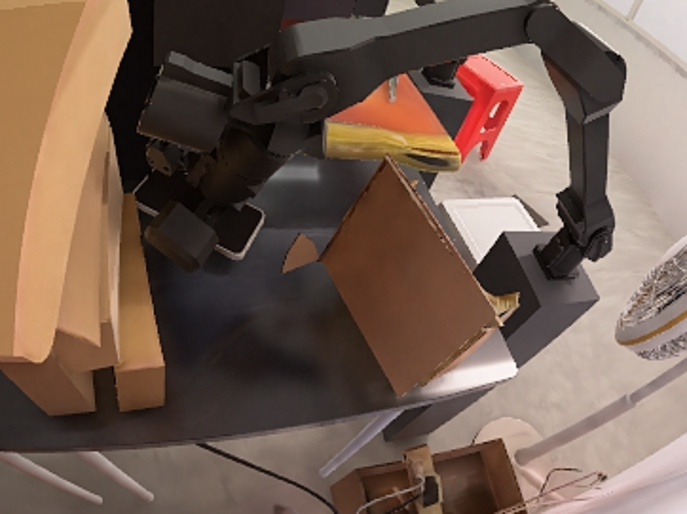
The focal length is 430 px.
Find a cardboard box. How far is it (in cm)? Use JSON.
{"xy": [405, 287], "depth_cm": 35.7}
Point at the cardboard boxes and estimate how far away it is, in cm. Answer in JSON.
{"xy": [25, 76], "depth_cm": 14.0}
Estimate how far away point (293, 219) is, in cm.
54.4
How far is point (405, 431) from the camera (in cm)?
101.3
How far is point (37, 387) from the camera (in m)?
0.27
